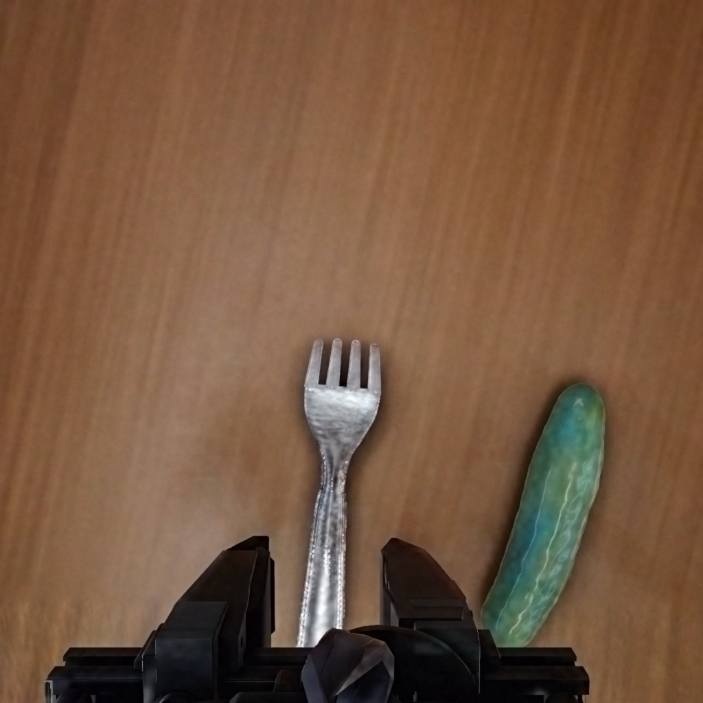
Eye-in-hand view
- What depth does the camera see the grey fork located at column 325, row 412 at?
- I'd estimate 7.3 inches.
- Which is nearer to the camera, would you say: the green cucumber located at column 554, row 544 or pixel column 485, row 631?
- Closer: pixel column 485, row 631
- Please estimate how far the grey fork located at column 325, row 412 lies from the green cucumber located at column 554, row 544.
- I'd say 2.8 inches.
